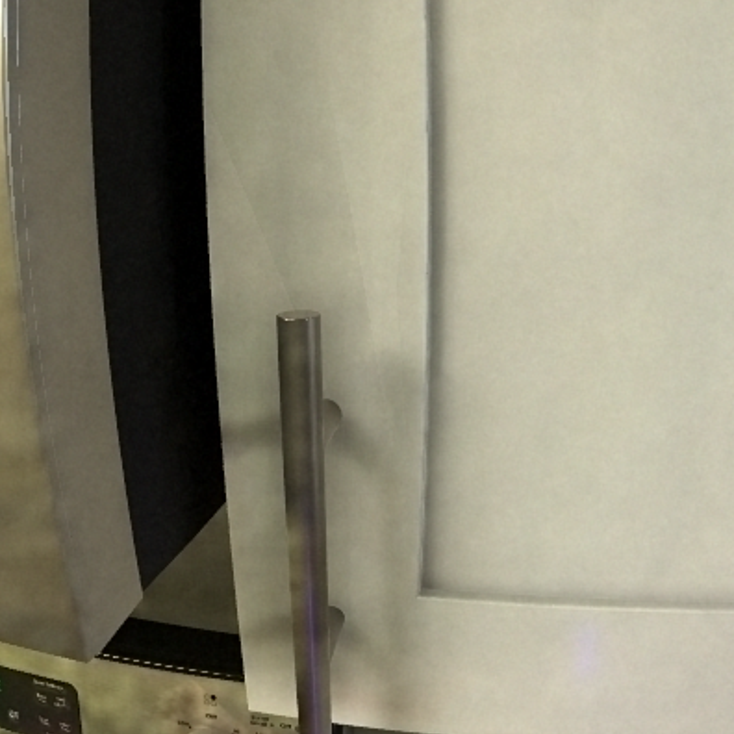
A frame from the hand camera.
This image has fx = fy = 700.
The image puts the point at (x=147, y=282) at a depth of 205 millimetres.
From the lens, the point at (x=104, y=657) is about 563 millimetres away.
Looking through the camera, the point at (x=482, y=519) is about 223 millimetres away.
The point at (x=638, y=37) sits 176 millimetres from the camera.
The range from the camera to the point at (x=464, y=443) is 217 millimetres.
